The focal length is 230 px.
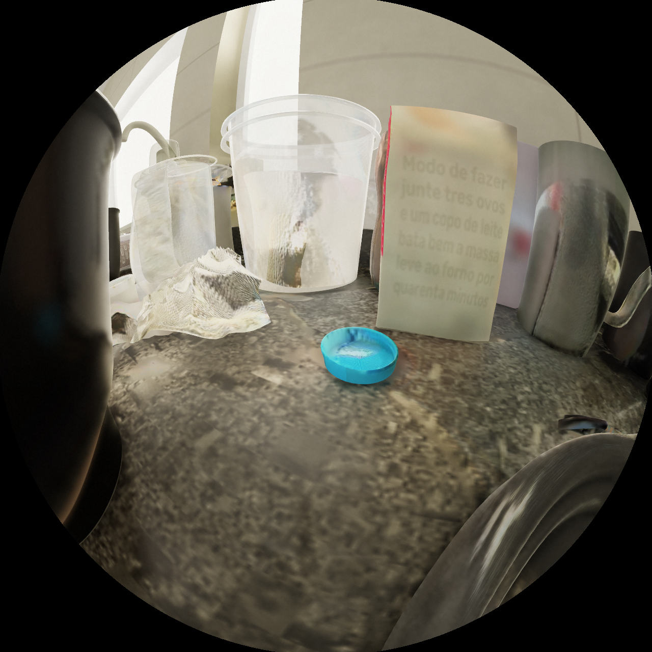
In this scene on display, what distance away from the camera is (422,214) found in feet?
0.520

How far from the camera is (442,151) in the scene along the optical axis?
126mm

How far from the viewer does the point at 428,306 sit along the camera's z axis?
0.194 m

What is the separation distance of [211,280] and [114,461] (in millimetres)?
149

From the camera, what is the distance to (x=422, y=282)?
0.610 feet

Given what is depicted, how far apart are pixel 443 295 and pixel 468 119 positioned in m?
0.162

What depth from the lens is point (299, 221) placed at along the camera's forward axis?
242 mm

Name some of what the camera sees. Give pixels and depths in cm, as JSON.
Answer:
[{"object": "large translucent bucket", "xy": [292, 220], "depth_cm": 24.1}, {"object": "blue plastic cap", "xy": [359, 361], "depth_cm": 17.3}, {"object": "crumpled white paper", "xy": [195, 298], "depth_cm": 15.9}, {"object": "grey pitcher", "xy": [555, 279], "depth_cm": 16.0}]

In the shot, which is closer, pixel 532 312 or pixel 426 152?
pixel 426 152

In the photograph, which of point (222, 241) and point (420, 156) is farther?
point (222, 241)

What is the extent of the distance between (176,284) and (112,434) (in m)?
0.139

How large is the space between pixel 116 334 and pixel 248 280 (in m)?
0.146

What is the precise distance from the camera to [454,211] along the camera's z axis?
5.85 inches

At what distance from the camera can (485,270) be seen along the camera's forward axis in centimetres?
16.0

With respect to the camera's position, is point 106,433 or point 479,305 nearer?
point 106,433

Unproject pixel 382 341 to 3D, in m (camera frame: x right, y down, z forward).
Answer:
(0.048, 0.013, 0.188)

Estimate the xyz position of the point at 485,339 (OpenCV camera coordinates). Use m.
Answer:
(0.163, 0.014, 0.192)

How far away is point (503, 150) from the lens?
105mm
